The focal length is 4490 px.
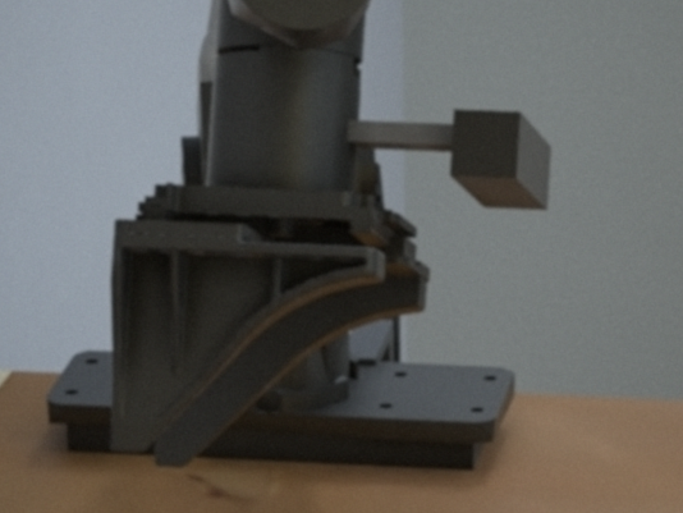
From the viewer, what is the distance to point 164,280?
168.0 centimetres

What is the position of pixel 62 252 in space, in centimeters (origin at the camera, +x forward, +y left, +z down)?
(266.2, 16.6, -0.2)

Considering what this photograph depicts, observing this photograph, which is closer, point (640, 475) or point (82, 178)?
point (640, 475)

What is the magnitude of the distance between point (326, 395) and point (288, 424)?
21mm

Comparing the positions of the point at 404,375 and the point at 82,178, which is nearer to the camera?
the point at 404,375

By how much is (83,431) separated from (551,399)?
0.706 feet

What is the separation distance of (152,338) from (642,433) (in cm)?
36.3

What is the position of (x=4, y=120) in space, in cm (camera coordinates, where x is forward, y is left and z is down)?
(250.3, 18.8, -7.6)

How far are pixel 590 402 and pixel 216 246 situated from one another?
394mm

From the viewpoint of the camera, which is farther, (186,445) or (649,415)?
(649,415)

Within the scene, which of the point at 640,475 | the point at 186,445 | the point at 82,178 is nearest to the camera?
the point at 186,445

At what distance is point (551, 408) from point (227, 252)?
0.378m

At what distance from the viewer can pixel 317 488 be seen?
1.921 m

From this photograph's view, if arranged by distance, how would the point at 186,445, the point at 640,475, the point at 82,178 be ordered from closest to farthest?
the point at 186,445 → the point at 640,475 → the point at 82,178

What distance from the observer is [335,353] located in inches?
76.75

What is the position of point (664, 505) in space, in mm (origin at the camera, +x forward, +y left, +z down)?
(1895, -136, 105)

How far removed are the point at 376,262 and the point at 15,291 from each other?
0.914 m

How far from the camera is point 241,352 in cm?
175.7

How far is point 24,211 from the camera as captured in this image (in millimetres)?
2561

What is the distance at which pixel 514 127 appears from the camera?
5.459ft

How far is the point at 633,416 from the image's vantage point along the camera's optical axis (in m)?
1.997

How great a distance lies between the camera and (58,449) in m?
1.970

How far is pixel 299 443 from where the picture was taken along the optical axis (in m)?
1.947
